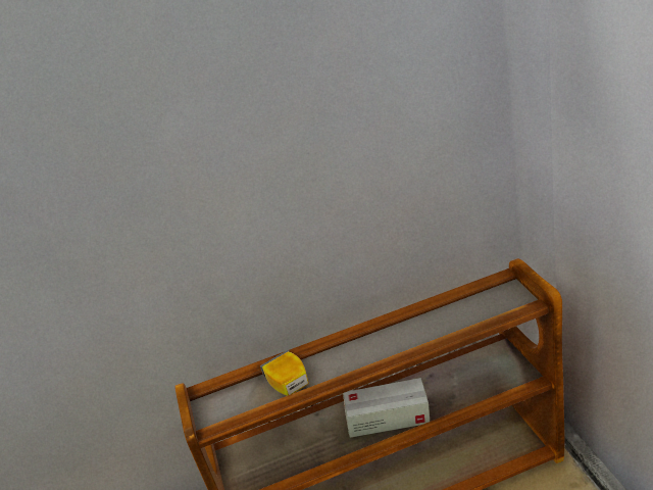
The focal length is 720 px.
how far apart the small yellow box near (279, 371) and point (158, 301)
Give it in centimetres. Roughly 20.0 cm.
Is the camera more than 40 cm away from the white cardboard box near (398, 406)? Yes.
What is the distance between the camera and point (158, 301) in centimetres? Roughly 96.4 cm.
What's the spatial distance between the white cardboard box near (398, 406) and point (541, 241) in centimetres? Roughly 33.3 cm.
